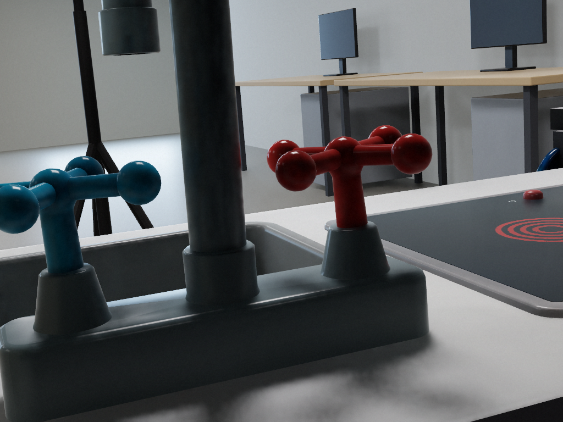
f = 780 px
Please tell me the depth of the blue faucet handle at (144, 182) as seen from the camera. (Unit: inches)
8.0 inches
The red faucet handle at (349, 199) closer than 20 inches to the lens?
yes
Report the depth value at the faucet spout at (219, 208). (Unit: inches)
8.7 inches
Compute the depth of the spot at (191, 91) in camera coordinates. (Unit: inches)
8.5 inches
